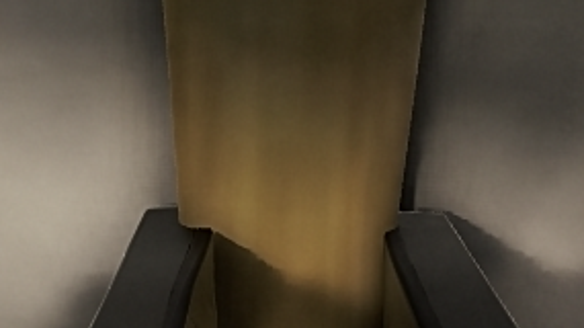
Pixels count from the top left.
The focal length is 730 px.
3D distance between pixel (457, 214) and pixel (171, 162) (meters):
0.030
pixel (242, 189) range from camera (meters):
0.064
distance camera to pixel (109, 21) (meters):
0.068
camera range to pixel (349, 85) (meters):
0.061
